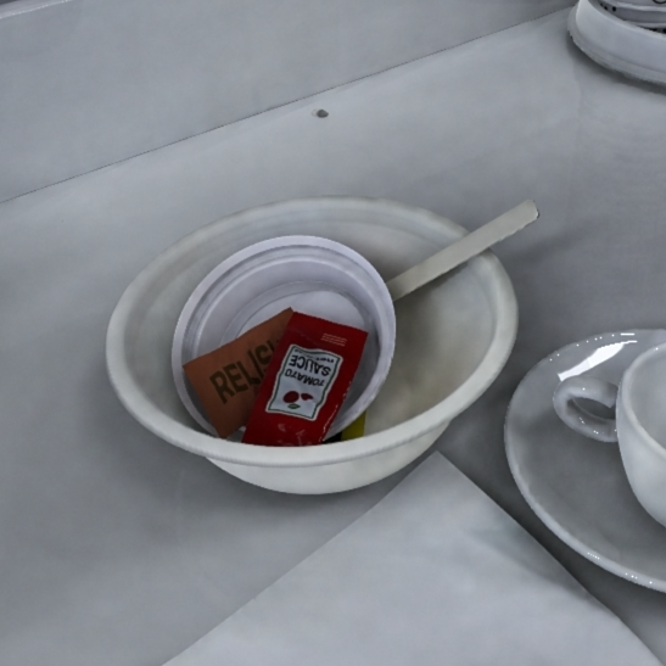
closer one (the white round tray at (658, 56), the red sachet at (296, 397)): red sachet
d_depth(point (476, 138), point (22, 415)) (inches): 5.7
camera range to the utensil at (497, 231) (inches): 12.4
direct distance the utensil at (497, 231)–the white round tray at (658, 56) (inches): 11.2
